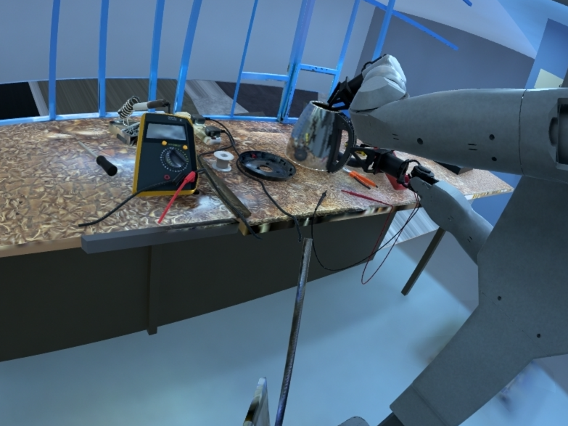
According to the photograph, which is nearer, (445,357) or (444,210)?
(445,357)

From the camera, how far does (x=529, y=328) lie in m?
0.492

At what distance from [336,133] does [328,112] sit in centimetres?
6.9

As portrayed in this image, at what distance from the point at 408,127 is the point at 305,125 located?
0.573 metres

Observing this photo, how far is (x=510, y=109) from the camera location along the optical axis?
1.158ft

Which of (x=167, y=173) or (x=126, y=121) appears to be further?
(x=126, y=121)

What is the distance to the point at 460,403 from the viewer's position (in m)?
0.602

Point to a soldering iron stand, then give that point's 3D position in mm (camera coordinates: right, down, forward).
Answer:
(123, 129), at (-462, -246, 925)

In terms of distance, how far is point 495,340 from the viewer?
0.546 meters

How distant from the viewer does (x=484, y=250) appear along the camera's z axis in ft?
1.854

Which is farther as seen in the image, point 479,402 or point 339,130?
point 339,130

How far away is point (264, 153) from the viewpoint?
1058mm

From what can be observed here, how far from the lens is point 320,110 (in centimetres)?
100.1

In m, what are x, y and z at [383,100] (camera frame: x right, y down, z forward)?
(0.170, -0.190, 0.559)

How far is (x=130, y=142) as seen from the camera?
0.903 meters

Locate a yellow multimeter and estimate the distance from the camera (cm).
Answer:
[167,138], 72.6 cm

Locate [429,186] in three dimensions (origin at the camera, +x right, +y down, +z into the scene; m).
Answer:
(0.391, -0.070, 0.884)

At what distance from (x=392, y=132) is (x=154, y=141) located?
0.484 m

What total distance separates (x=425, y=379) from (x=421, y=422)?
0.421ft

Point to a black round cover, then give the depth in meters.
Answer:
(252,158), 1.037 meters
